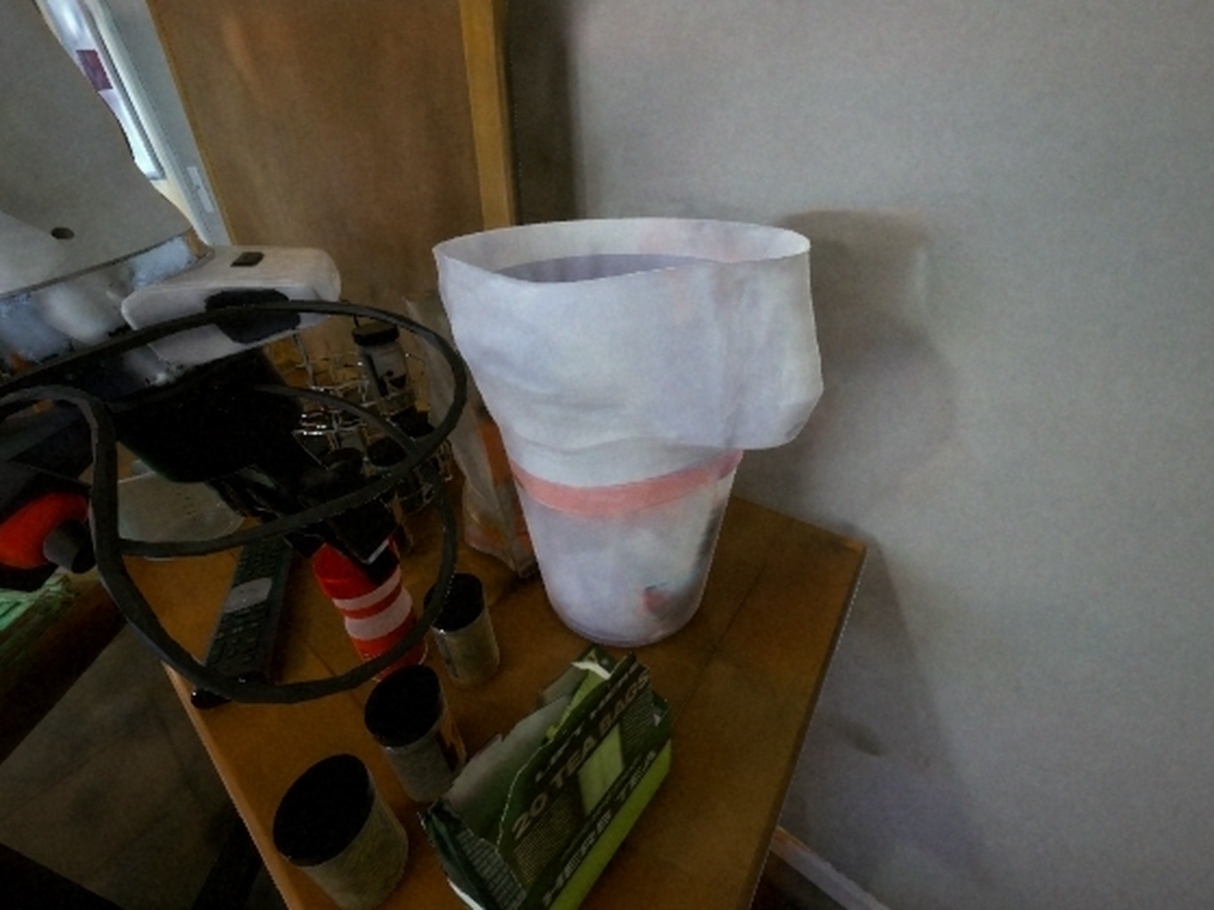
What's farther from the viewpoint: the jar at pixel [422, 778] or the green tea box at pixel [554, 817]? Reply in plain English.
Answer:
Looking at the jar at pixel [422, 778] and the green tea box at pixel [554, 817], the one further back is the jar.
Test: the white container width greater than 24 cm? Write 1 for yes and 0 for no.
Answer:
0
